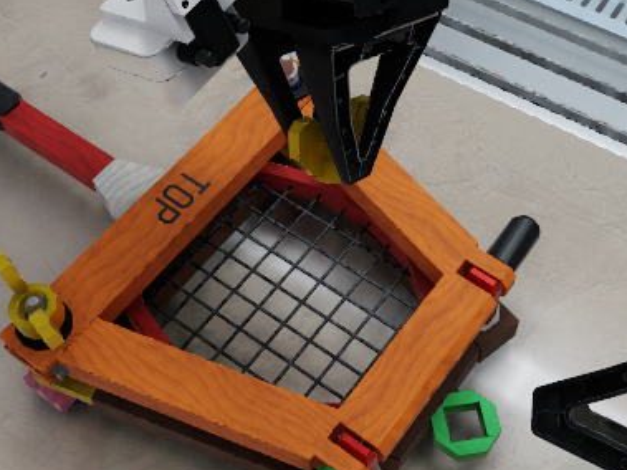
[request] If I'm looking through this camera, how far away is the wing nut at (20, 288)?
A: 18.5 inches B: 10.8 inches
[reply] A
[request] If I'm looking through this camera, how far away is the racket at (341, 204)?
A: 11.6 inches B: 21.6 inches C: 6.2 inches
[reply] B
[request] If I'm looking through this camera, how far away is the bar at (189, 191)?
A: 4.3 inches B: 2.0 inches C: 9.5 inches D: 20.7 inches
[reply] D
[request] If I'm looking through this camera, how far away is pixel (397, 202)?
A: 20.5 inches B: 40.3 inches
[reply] A
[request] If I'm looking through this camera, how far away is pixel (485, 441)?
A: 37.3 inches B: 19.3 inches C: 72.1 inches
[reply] B
